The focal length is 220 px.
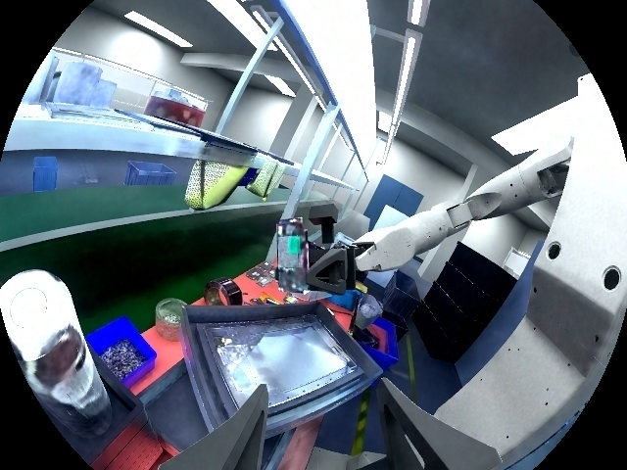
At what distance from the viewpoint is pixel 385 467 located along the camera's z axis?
0.303 metres

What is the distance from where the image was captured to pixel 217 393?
21.7 centimetres

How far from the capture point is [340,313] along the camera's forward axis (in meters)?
0.859

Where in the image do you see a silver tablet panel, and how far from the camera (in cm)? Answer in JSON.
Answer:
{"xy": [308, 353], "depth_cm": 35.3}

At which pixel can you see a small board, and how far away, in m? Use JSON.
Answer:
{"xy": [292, 269], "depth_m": 0.276}

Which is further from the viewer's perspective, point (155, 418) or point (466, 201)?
point (466, 201)

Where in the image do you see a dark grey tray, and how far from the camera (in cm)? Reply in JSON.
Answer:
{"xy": [205, 352], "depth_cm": 26.3}

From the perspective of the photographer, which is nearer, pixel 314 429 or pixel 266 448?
pixel 266 448

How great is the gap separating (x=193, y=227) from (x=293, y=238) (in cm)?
86.6

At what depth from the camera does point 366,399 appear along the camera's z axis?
126.0 cm

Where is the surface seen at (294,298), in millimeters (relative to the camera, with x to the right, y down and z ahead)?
(-73, 240, 818)

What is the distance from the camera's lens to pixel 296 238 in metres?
0.273

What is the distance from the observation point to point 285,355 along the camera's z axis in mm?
328

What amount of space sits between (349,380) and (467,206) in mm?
601

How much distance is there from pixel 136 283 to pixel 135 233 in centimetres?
29.5

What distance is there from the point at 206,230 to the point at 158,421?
2.957 ft

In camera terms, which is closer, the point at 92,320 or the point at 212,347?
the point at 212,347

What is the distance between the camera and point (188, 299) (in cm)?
55.7

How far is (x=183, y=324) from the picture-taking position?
0.913ft

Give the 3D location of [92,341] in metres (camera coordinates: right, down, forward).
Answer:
(-0.413, 0.199, 0.230)
